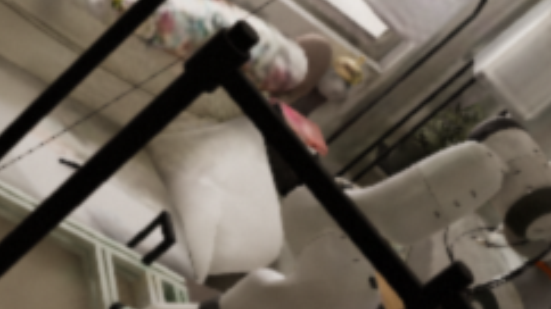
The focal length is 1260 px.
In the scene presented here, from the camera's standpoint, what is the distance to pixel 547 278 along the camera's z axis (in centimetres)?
232.3

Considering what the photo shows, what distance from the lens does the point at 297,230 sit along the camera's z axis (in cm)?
200.0

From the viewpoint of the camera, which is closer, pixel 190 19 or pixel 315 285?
pixel 315 285

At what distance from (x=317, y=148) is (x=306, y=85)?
217 mm

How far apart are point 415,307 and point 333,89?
9.422ft

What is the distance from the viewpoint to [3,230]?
2.088m

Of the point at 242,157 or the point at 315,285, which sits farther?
the point at 242,157

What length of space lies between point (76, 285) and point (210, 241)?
1245 millimetres

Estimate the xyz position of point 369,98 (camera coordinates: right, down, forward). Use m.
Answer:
(0.327, -0.193, 4.370)

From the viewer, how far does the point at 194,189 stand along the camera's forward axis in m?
3.495

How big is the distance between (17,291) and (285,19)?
219.3 centimetres

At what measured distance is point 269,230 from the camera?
3593mm

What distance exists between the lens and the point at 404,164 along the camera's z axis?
4.234m

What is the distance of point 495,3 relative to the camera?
13.806 ft

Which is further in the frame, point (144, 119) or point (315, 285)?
point (315, 285)

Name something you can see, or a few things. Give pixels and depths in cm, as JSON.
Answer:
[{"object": "white pillow", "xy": [219, 191], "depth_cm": 351.3}]

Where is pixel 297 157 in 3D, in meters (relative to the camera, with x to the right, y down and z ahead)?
(0.023, 0.004, 1.321)

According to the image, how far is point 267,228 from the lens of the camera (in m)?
3.589
